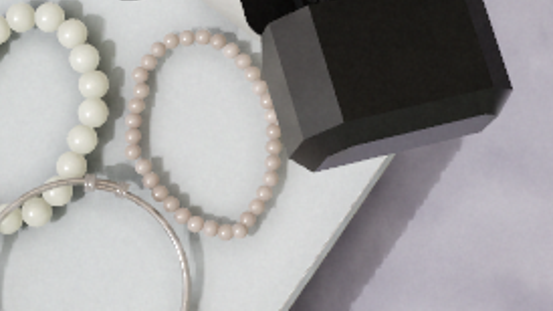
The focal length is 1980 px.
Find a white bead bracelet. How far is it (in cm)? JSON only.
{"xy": [15, 17], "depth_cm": 67.4}
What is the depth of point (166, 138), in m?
0.680
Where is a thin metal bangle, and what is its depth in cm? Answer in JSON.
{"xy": [89, 180], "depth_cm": 66.0}
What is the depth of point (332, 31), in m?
0.524
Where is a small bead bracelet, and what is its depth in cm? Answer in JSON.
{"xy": [271, 160], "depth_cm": 67.7}
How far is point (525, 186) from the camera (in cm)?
69.4
